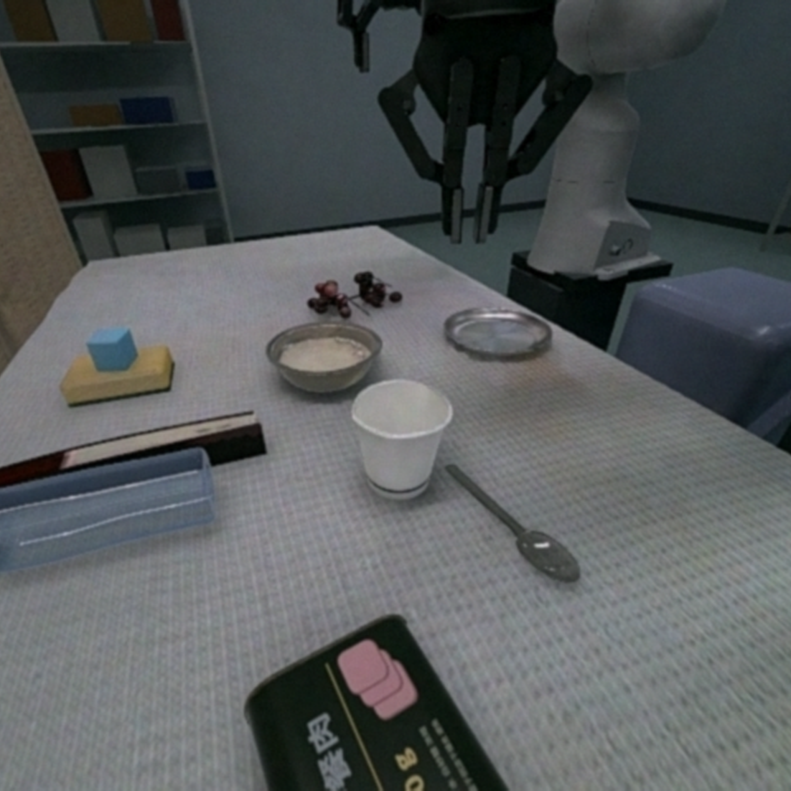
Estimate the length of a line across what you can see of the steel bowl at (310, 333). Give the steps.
Actual span ≈ 12.3 cm
Edge pixels: (266, 356), (377, 356)
Span in the image = 377 − 266 = 111 px
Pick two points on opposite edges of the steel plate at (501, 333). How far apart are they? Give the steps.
Actual span ≈ 13.9 cm
Edge pixels: (444, 331), (552, 331)
Span in the image = 552 − 444 = 108 px
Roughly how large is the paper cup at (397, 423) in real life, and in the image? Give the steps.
Actual span ≈ 9.5 cm
Edge pixels: (374, 489), (413, 380)
Span in the image = √((413 − 374)² + (489 − 380)²) = 116 px
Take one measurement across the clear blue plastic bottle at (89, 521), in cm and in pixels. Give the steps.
Actual span ≈ 5.7 cm
Edge pixels: (78, 471), (96, 550)
Span in the image = √((96 − 78)² + (550 − 471)²) = 81 px
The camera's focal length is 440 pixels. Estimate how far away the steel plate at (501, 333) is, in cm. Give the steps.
Distance from the camera = focal length × actual span / span in the image = 440 × 13.9 / 108 = 56.6 cm
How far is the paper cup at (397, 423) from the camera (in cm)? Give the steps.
Distance from the camera = focal length × actual span / span in the image = 440 × 9.5 / 116 = 36.0 cm
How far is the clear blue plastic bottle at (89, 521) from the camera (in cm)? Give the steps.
Distance from the camera = focal length × actual span / span in the image = 440 × 5.7 / 81 = 31.0 cm
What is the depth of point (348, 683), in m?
0.199
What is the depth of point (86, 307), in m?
0.756
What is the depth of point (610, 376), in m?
0.500
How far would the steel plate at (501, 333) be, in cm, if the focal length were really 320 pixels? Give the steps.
Distance from the camera = focal length × actual span / span in the image = 320 × 13.9 / 108 = 41.2 cm
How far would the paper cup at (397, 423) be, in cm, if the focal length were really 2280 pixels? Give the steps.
Distance from the camera = focal length × actual span / span in the image = 2280 × 9.5 / 116 = 186.7 cm
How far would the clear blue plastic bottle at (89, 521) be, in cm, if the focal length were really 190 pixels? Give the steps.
Distance from the camera = focal length × actual span / span in the image = 190 × 5.7 / 81 = 13.4 cm
